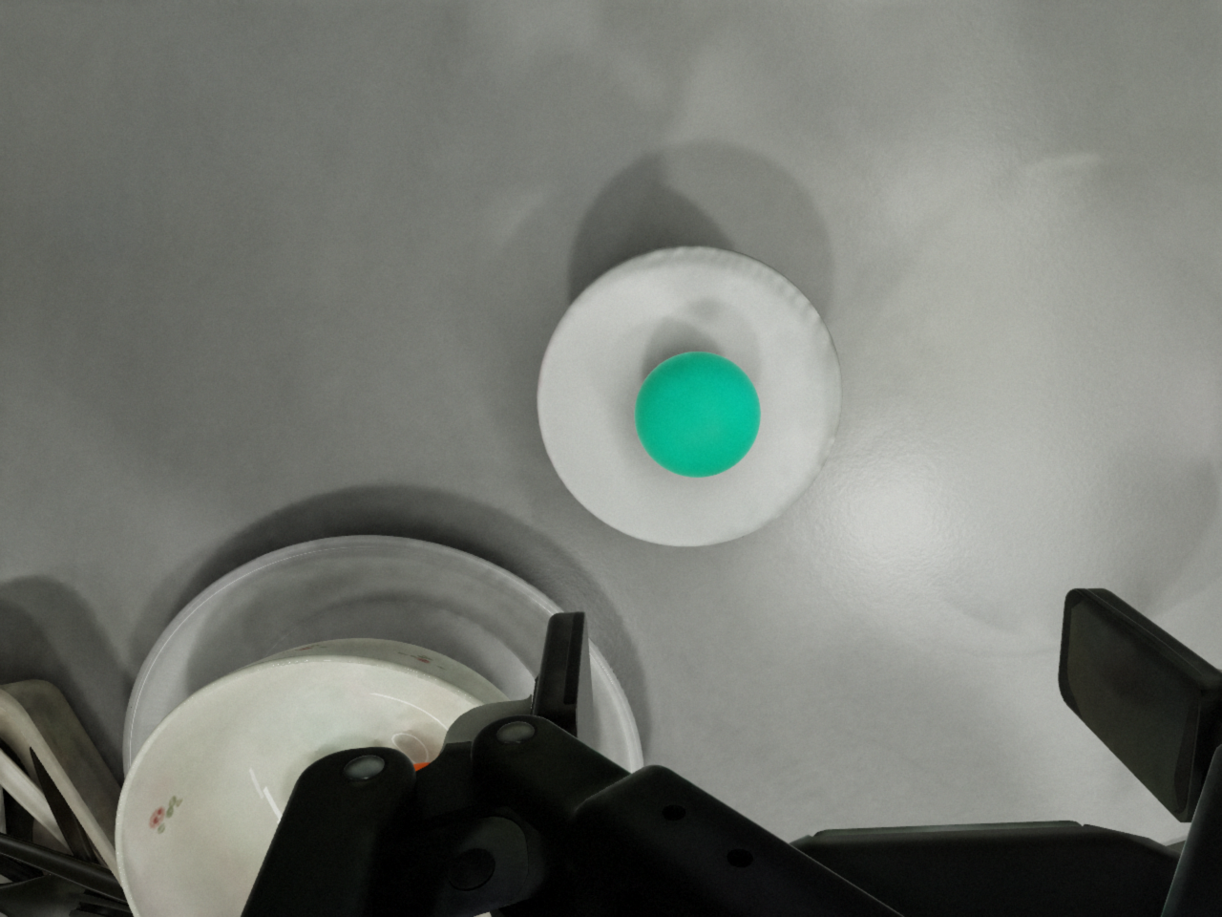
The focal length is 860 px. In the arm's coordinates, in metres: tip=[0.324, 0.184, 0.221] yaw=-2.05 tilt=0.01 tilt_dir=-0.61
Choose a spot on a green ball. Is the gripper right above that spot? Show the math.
Green ball: at (694, 394)
Spot straight below the gripper: (729, 458)
Gap right in the picture ≈ -0.014 m
Gap up in the picture ≈ 0.029 m
Picture right, in the arm's axes = (cos(yaw), sin(yaw)) = (cos(-2.05), sin(-2.05)) = (-0.461, -0.887)
Picture up, in the arm's axes = (-sin(yaw), cos(yaw)) = (0.887, -0.461)
Move = gap right × picture right + gap up × picture up = -0.014 × (-0.461, -0.887) + 0.029 × (0.887, -0.461) = (0.032, -0.001) m
Goal = tip + move = (0.324, 0.184) + (0.032, -0.001) = (0.356, 0.183) m
Distance to move = √(0.032² + (-0.001)²) = 0.032 m
Lined up (within 0.02 m)? 0.032 ≥ 0.02, so no
